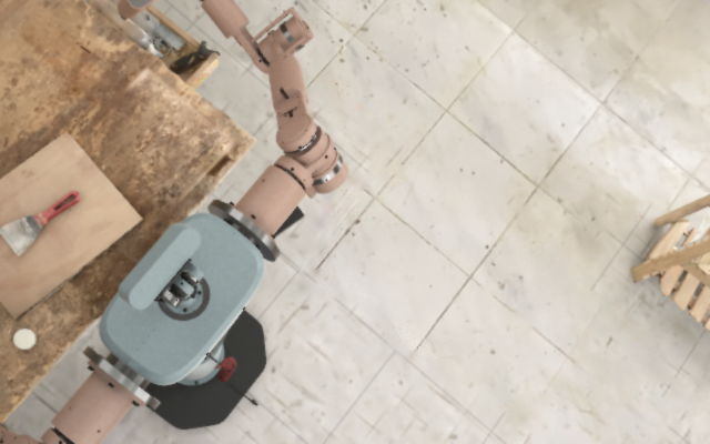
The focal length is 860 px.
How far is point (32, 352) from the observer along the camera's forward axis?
6.511 ft

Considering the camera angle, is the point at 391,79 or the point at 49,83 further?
the point at 391,79

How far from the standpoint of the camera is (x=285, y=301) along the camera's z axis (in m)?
3.008

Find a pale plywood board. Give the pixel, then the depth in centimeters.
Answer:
[44, 172], 207.3 centimeters

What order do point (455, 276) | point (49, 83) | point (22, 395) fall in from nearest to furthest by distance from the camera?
point (22, 395), point (49, 83), point (455, 276)

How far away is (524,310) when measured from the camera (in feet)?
10.346

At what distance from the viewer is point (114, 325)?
147.6 centimetres

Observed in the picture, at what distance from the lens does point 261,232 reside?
1.581m

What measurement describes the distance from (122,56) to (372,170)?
1.211 meters

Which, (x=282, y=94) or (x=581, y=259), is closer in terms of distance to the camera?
(x=282, y=94)

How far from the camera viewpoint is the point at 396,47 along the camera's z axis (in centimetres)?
330.1

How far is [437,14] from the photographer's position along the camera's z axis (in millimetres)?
3363

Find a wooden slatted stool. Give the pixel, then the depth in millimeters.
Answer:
(677, 259), 2947 millimeters

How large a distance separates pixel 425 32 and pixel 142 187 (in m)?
1.598

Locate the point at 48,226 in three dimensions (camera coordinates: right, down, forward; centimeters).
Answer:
(-73.3, 1.2, 204.6)

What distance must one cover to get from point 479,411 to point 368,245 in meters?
0.708

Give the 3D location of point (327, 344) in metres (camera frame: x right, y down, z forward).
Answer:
(-0.095, 0.429, 3.001)

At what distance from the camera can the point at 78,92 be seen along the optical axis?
2139 mm

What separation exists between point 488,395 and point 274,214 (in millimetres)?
1685

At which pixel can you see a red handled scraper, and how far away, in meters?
[19,231], 2.025 meters
